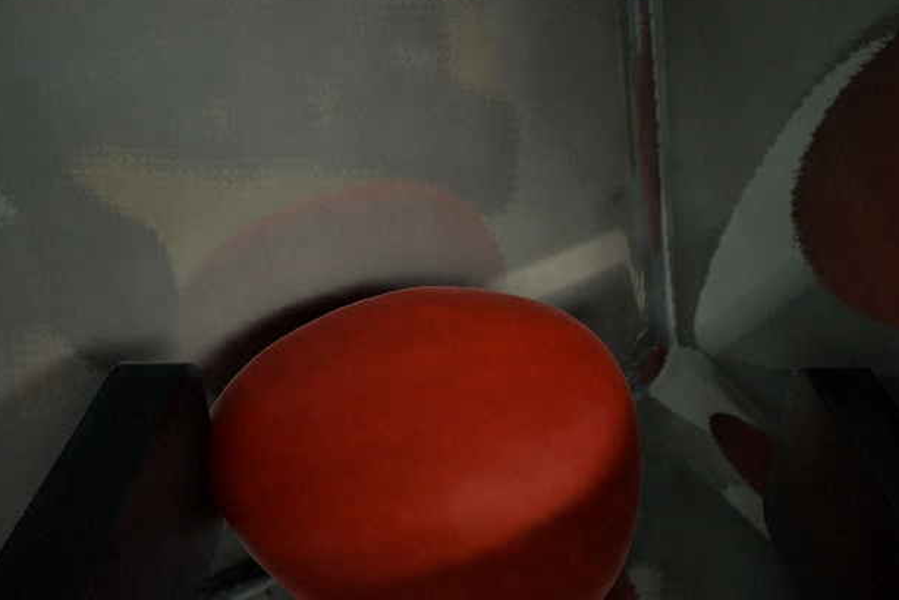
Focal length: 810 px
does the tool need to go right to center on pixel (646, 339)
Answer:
Yes.
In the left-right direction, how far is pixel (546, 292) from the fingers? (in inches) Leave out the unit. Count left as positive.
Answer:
-0.3
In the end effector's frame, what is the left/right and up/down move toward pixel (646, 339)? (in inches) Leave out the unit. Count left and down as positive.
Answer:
(-1.0, 0.6)
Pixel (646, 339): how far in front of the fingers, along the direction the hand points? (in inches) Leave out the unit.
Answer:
1.2
